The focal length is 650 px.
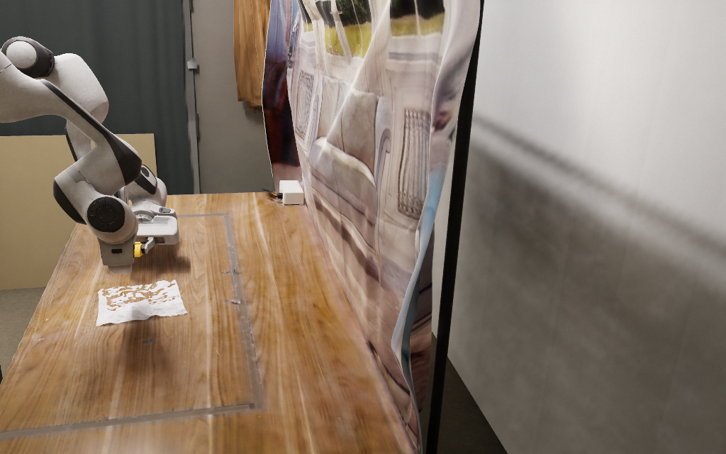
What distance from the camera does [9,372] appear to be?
1.292 meters

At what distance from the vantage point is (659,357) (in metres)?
1.546

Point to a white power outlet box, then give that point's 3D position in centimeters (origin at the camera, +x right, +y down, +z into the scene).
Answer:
[296, 191], at (-23.3, -12.5, 225.9)

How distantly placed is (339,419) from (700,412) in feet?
2.675

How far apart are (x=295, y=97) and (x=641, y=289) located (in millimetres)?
1146

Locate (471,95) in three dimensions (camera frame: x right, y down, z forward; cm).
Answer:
(16.2, -19.8, 97.4)

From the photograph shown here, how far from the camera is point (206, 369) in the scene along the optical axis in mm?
1326

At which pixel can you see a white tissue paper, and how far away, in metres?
[132,310], 1.516 metres

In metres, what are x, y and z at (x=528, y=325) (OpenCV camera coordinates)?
(0.561, 0.335, 2.197)

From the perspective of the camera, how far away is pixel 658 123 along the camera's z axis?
1.514 m

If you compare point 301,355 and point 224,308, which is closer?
point 301,355

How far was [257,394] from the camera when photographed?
1.256 meters

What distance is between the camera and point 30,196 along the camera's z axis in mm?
3275

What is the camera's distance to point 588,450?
73.48 inches

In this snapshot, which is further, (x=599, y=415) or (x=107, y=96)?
(x=107, y=96)

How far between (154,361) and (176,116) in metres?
2.220

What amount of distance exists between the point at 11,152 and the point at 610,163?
280.1cm

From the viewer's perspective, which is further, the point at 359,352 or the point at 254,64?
the point at 254,64

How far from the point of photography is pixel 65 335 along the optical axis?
1.426 metres
